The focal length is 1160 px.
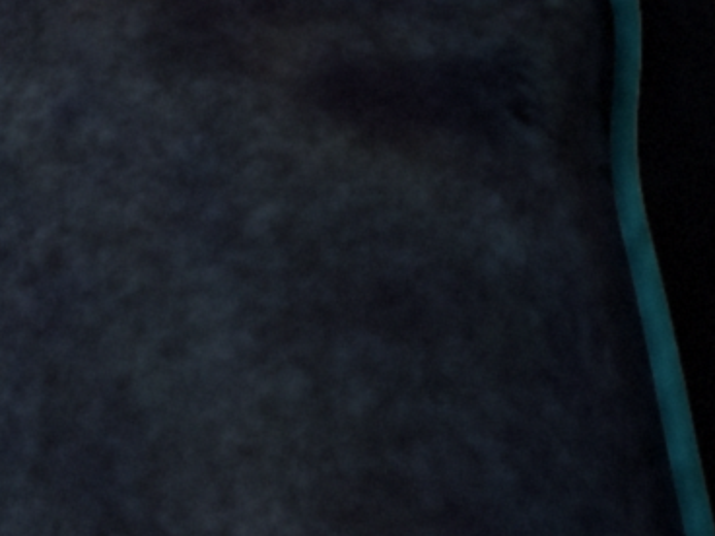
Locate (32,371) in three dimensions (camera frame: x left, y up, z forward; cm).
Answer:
(4.7, -1.5, 16.7)

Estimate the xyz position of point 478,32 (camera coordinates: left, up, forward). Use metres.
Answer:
(-0.017, 0.033, 0.163)

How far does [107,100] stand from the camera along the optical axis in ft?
0.57

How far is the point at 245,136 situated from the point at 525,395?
53 millimetres

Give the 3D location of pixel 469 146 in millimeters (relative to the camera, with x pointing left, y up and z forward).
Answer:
(-15, 16, 156)

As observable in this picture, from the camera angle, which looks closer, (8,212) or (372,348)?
(372,348)

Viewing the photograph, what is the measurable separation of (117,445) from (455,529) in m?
0.05

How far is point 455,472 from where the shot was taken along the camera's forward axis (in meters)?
0.14

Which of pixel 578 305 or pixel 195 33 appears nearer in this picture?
pixel 578 305

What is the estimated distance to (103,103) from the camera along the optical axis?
0.568 ft

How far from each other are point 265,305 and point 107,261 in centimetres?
2.6

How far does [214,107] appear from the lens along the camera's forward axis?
165 millimetres

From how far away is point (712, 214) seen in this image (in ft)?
0.59

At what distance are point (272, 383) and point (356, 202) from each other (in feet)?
0.09

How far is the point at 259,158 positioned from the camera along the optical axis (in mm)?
160

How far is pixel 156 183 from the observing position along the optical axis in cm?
16.4

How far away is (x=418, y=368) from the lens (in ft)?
0.48

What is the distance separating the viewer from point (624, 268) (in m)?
0.16

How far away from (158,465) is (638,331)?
65 millimetres

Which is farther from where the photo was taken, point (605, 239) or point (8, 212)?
point (8, 212)

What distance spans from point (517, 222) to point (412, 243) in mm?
14
